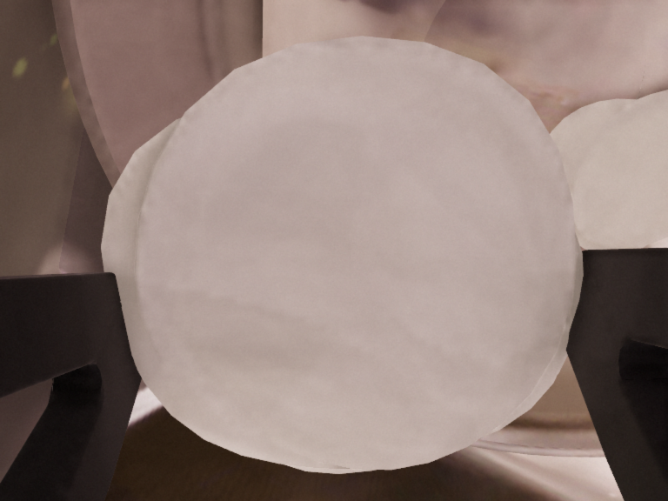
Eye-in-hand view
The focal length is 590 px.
Between the surface at (561,170) and the surface at (362,192), the distance is 22 millimetres.
The image puts the surface at (139,434) at a depth of 304 millimetres.
The camera depth at the surface at (561,170) is 63 millimetres.
The camera sees the surface at (362,192) at a depth of 63 millimetres.
The surface at (221,281) has a depth from the camera of 69 millimetres.
In this image, the depth of the surface at (615,367) is roughly 67 millimetres.
The camera's distance to the surface at (479,433) comes out to 83 millimetres.
